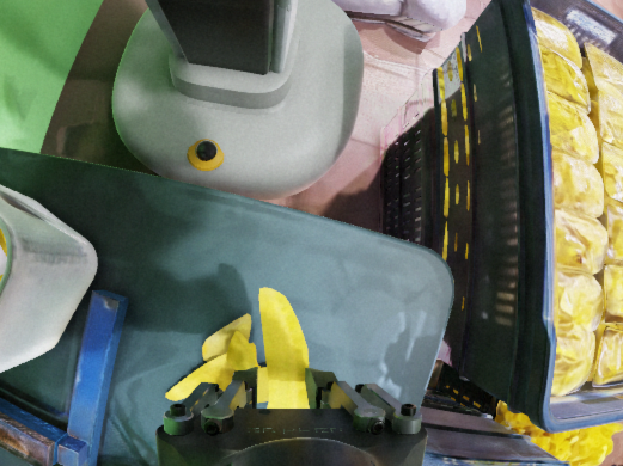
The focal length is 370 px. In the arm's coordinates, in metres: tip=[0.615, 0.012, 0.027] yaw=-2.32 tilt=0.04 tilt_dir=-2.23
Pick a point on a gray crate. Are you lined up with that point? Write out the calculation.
Gray crate: pixel (454, 459)
Where the gripper would land: (274, 347)
Error right in the picture ≈ 0.248 m
Error up in the picture ≈ -0.180 m
Picture right, in the arm's axes = (cos(yaw), sin(yaw)) = (cos(-2.32), sin(-2.32)) = (-0.681, -0.732)
Picture up, in the arm's axes = (-sin(yaw), cos(yaw)) = (0.732, -0.681)
Move = error right × picture right + error up × picture up = 0.248 × (-0.681, -0.732) + (-0.180) × (0.732, -0.681) = (-0.301, -0.059) m
Goal = tip + move = (0.615, 0.012) + (-0.301, -0.059) = (0.314, -0.047) m
Length of the move = √((-0.301)² + (-0.059)²) = 0.307 m
Lined up (within 0.02 m)? 0.307 ≥ 0.02, so no
